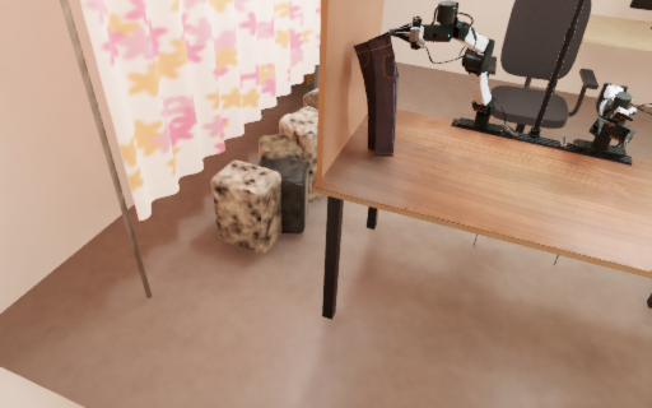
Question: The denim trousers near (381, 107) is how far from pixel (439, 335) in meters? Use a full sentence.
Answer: As the crow flies, pixel (439, 335) to the denim trousers near (381, 107) is 1.08 metres.

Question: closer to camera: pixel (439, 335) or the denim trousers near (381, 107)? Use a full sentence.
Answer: Of the two, pixel (439, 335) and the denim trousers near (381, 107), the one nearest the camera is the denim trousers near (381, 107).

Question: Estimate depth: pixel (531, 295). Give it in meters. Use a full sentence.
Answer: The range from the camera to pixel (531, 295) is 2.35 metres.

